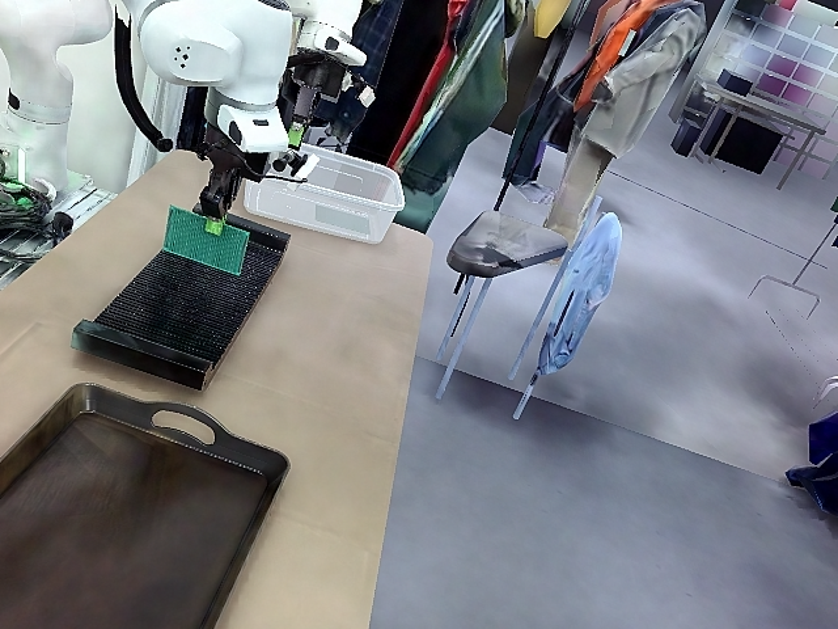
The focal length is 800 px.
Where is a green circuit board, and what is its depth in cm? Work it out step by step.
Position in the image: (185, 223)
Endpoints: (166, 227), (244, 254)
Size in the image = sqrt((244 - 166)**2 + (254 - 227)**2) = 83 px
True size ~ 12.0 cm
Depth = focal length * true size / size in the image = 800 * 12.0 / 83 = 115.7 cm
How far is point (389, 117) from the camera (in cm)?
275.8
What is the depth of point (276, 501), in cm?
96.4
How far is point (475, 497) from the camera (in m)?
2.50
